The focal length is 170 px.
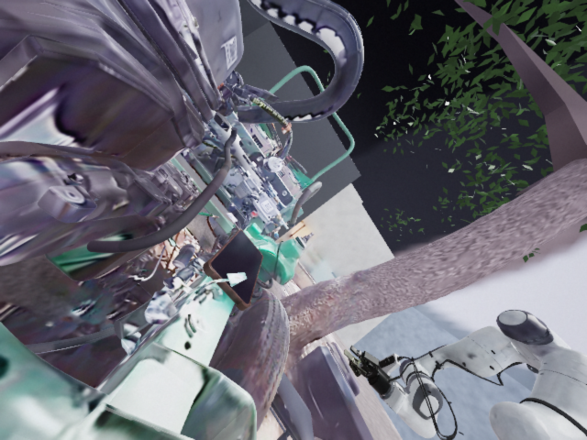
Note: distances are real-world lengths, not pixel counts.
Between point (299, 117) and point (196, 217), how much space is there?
1.37 metres

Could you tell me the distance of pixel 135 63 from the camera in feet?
0.40

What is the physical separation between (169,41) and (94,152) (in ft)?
0.44

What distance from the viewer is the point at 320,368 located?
1.03m

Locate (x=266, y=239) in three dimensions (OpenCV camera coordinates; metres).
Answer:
(-0.066, 0.048, 0.424)

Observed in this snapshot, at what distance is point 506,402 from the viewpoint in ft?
1.31

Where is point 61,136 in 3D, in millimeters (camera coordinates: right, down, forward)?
(-167, -60, 125)

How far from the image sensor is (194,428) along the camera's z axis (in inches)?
5.06

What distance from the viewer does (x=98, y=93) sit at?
11.5 cm

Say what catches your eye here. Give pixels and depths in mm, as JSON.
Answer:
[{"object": "black smartphone", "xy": [234, 250], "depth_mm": 268}]

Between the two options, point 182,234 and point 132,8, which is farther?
point 182,234

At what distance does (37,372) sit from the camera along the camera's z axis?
7.8 centimetres

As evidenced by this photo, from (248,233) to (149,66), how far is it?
1.009 ft

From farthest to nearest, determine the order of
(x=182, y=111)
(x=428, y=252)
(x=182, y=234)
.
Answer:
(x=428, y=252) > (x=182, y=234) > (x=182, y=111)

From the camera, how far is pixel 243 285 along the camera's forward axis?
231 mm

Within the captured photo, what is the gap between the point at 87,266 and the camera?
10.01 inches

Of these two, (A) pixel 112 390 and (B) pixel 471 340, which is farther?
(B) pixel 471 340

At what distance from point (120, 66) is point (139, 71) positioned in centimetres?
1.3
